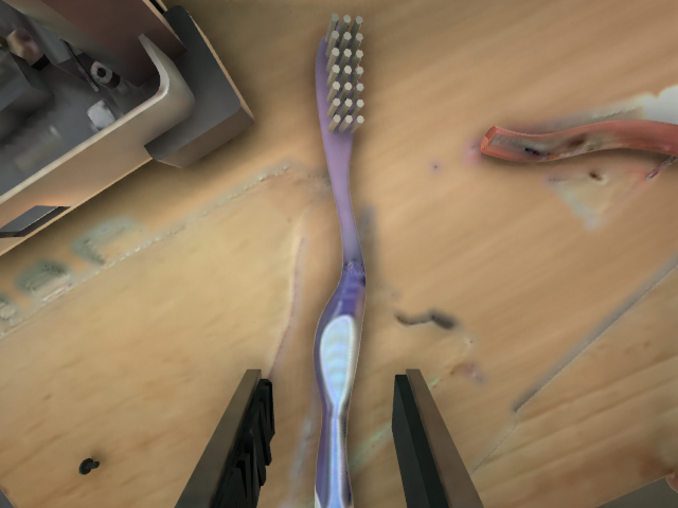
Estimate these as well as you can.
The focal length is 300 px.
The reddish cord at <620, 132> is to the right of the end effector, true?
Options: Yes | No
Yes
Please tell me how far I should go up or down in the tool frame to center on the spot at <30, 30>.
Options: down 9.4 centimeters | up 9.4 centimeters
up 9.4 centimeters
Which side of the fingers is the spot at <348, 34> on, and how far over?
right 0.4 centimeters
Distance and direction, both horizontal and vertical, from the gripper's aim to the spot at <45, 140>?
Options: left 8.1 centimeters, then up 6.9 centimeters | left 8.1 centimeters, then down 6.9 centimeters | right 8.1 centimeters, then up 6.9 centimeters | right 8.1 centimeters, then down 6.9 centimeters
left 8.1 centimeters, then up 6.9 centimeters
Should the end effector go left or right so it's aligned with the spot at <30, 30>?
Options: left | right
left
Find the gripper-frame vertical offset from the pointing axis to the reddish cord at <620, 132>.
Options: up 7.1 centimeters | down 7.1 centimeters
up 7.1 centimeters
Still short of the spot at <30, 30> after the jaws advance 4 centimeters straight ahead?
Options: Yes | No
No
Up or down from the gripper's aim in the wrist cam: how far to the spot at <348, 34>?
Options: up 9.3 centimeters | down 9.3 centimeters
up 9.3 centimeters
